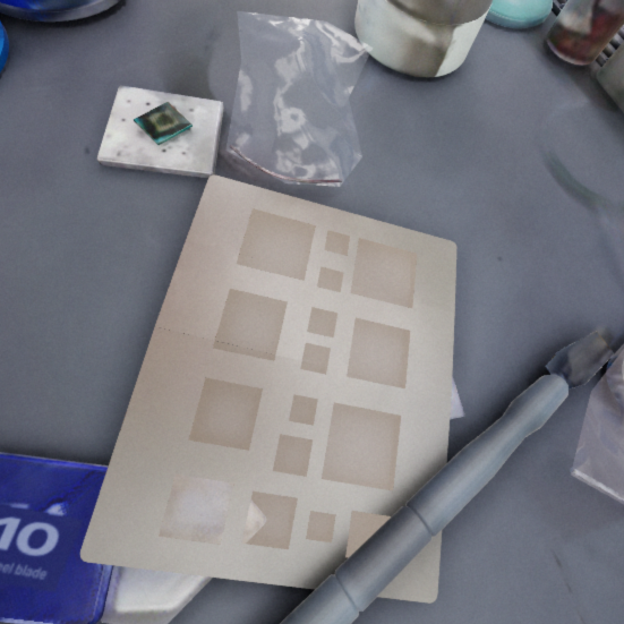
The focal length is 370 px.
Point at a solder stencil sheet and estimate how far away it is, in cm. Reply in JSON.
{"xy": [195, 436], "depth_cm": 9.0}
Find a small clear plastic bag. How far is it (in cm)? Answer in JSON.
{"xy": [307, 82], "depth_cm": 10.6}
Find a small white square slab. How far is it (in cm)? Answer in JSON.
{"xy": [205, 137], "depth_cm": 12.3}
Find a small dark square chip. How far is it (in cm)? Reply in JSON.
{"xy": [165, 114], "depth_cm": 12.2}
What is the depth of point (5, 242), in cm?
10.5
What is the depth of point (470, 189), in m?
0.137
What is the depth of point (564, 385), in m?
0.103
